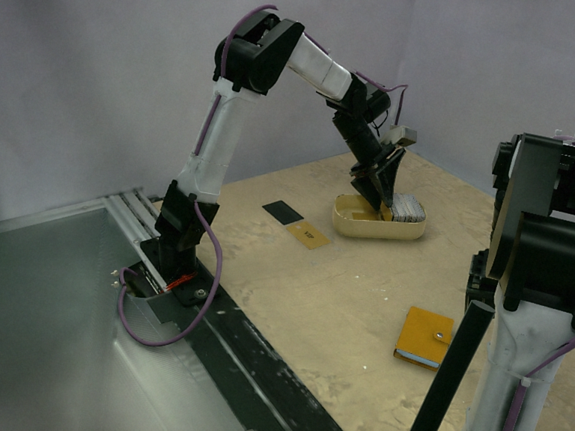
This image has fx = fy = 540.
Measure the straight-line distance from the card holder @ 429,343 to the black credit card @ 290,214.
43.0 cm
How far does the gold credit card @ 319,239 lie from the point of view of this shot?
106.2 cm
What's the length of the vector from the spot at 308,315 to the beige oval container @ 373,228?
26.4 cm
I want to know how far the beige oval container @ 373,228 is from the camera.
106.1 cm
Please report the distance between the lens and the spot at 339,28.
126.2 cm
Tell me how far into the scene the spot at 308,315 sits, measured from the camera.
88.2 cm
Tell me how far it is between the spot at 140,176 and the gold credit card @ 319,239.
41.3 cm
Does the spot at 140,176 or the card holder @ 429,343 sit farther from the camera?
the spot at 140,176
